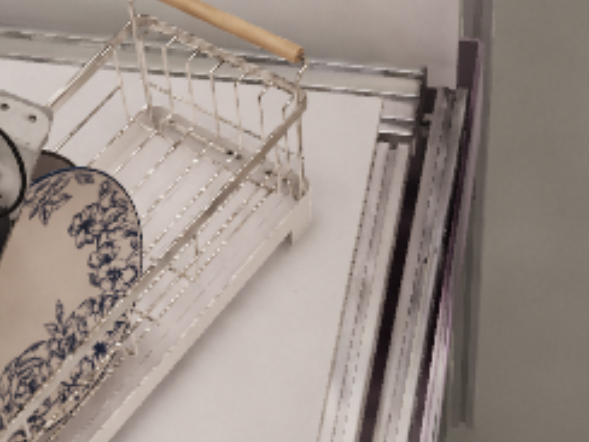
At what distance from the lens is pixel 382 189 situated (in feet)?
5.630

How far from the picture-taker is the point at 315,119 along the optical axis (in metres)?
1.746

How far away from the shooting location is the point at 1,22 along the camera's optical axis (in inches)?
73.08

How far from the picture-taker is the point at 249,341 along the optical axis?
5.220 ft

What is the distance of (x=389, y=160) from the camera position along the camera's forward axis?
1738mm

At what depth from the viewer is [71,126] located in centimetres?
175.5

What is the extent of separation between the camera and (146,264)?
161.5cm

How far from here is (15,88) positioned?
178.9 centimetres

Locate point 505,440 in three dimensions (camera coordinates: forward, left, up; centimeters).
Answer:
(240.4, -27.2, -28.3)

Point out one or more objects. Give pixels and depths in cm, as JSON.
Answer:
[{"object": "wire dish rack", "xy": [242, 27], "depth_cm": 155.3}]

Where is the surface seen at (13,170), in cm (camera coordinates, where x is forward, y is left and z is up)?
(122.2, 18.0, 3.2)
